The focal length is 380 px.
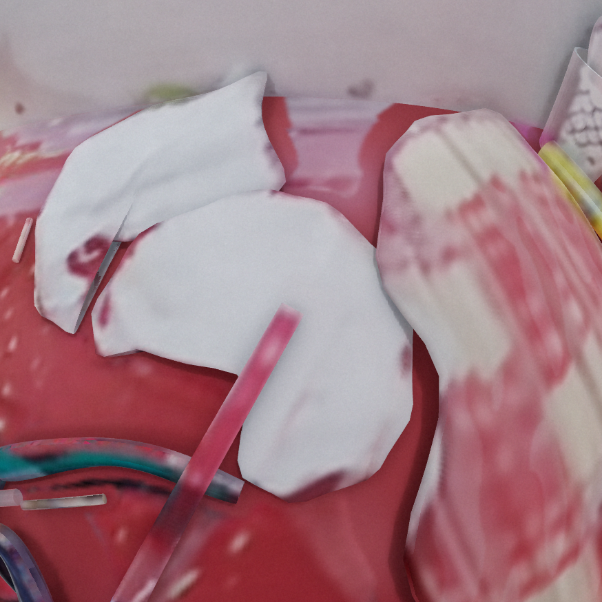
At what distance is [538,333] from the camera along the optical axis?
149mm

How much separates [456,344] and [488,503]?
6.5cm

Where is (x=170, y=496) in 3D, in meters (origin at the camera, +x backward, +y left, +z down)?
(-0.122, 0.046, 0.072)

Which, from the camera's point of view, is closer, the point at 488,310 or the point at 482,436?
the point at 482,436

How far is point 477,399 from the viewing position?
13.8 centimetres

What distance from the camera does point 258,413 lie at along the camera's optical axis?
0.144m

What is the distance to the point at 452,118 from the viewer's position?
0.774 feet

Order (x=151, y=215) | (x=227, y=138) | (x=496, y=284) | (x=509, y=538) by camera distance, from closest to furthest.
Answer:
(x=509, y=538) → (x=496, y=284) → (x=151, y=215) → (x=227, y=138)

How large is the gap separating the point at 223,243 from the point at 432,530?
151 millimetres

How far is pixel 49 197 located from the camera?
0.190 m

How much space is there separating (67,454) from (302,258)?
0.439 feet

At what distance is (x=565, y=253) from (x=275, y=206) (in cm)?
15.9

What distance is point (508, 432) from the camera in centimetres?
12.9

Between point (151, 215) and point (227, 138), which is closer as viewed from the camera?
point (151, 215)

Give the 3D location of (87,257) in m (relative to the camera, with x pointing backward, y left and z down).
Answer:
(-0.170, 0.106, -0.022)

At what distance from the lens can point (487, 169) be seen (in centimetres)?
20.1

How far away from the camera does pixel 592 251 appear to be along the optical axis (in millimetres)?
177
